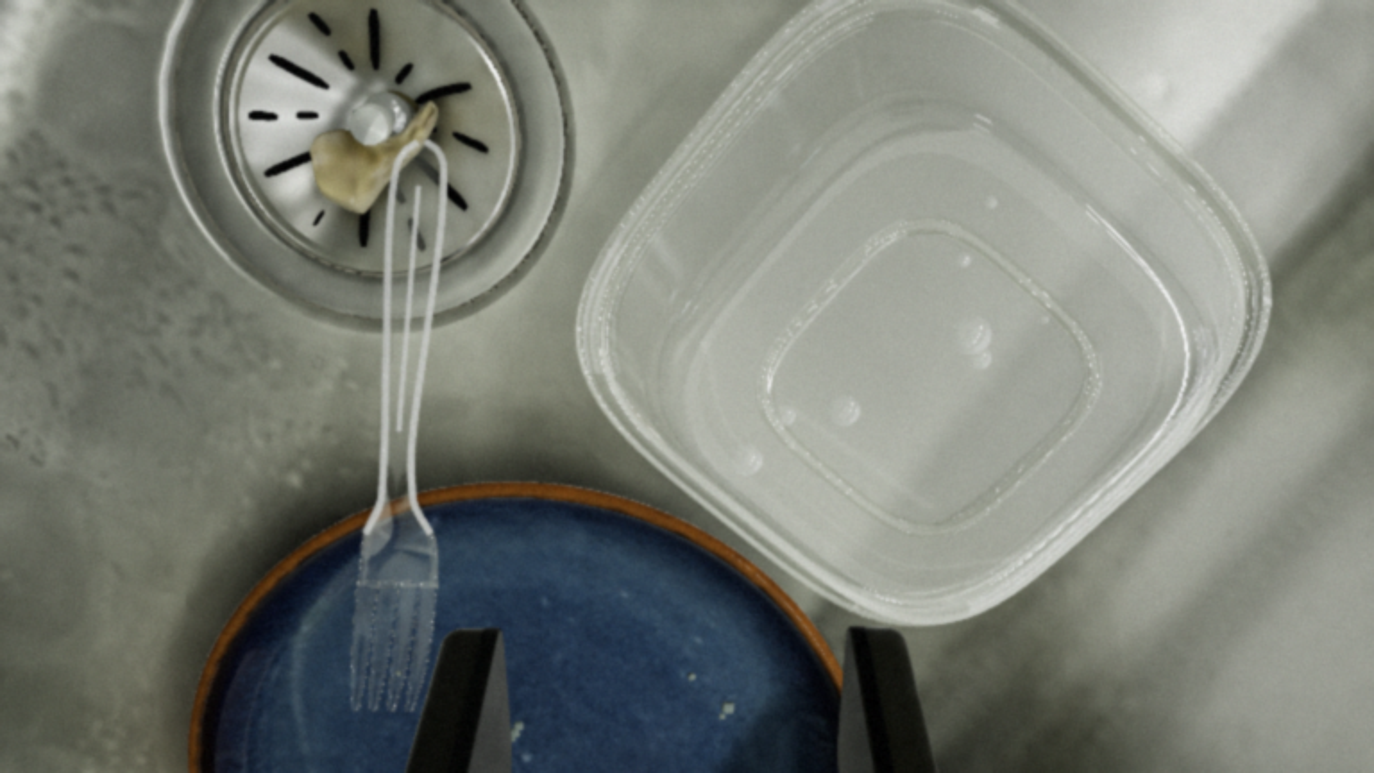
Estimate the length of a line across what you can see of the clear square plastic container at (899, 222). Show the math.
Real size: about 15.4 cm
Edge pixels: (728, 527), (1116, 84)
Size in pixels = sqrt((1116 - 728)^2 + (527 - 84)^2) = 589 px
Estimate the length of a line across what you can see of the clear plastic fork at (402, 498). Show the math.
Real size: about 16.8 cm
Edge pixels: (388, 710), (428, 139)
Size in pixels = sqrt((428 - 388)^2 + (710 - 139)^2) = 572 px
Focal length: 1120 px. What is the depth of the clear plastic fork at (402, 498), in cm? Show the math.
Depth = focal length * real size / size in pixels = 1120 * 16.8 / 572 = 32.9 cm
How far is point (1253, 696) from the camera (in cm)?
28.4
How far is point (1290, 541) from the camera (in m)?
0.301
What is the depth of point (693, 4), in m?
0.309
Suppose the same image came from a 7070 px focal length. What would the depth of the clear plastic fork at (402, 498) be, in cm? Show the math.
Depth = focal length * real size / size in pixels = 7070 * 16.8 / 572 = 207.7 cm
